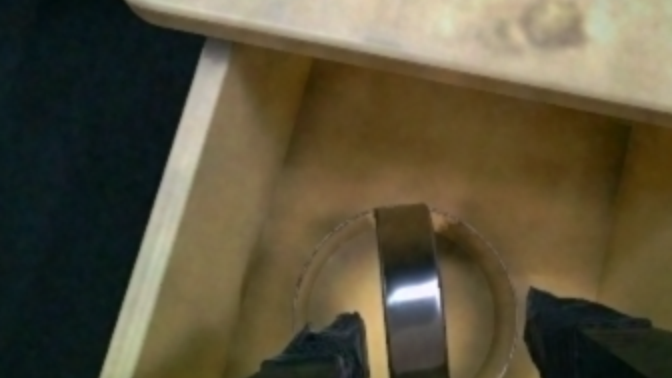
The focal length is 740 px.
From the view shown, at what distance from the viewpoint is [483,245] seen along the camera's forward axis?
19.3cm

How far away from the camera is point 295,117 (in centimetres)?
23.0

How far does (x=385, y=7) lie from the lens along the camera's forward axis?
13.5 centimetres

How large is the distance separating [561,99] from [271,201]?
0.366 ft

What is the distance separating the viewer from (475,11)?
134 millimetres

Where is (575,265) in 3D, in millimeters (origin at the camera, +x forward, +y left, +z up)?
(220, -72, -23)

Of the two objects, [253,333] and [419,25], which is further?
[253,333]

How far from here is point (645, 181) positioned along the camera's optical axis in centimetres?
19.8

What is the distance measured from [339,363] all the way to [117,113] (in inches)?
6.23

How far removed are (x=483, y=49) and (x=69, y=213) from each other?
0.528 ft

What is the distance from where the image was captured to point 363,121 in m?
0.23

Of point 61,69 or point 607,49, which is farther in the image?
point 61,69

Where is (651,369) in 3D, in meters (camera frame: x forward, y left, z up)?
(0.093, -0.041, -0.023)

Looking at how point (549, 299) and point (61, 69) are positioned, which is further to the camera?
point (61, 69)

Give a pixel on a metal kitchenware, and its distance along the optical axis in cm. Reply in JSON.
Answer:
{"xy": [411, 345], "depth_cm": 14.5}

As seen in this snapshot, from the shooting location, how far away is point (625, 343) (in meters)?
0.11

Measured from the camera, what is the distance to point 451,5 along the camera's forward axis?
13.4 cm
